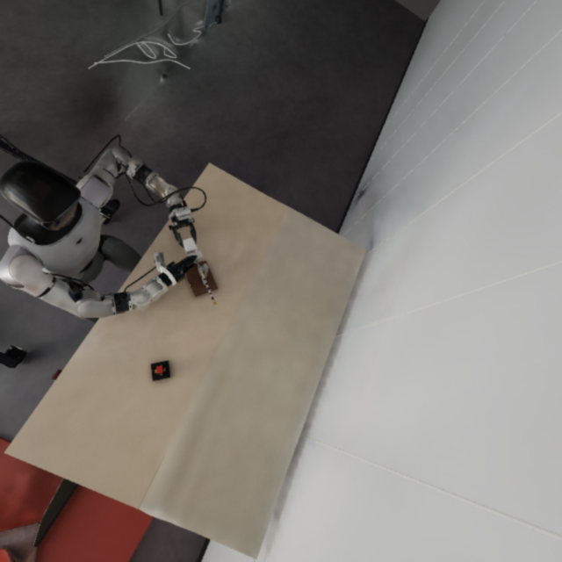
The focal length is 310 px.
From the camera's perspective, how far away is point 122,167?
1.02m

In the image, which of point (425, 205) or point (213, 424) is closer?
point (213, 424)

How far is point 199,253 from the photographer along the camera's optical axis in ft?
3.56

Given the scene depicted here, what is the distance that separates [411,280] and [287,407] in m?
0.62

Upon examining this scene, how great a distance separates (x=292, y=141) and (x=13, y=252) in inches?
87.93

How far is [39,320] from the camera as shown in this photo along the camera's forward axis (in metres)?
1.67

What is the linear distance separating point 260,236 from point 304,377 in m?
0.59

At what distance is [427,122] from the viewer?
1712 mm

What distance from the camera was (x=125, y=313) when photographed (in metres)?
1.08

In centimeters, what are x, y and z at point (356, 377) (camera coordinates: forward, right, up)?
(103.1, 24.6, -31.5)

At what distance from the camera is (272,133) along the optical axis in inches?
99.91

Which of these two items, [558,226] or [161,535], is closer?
[558,226]

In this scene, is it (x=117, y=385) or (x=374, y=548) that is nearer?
(x=374, y=548)

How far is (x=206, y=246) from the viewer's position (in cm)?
124.1

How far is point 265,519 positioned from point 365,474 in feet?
1.55

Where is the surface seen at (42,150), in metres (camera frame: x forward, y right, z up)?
(1.955, -1.481, 0.810)

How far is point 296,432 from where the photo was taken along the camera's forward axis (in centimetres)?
112.5
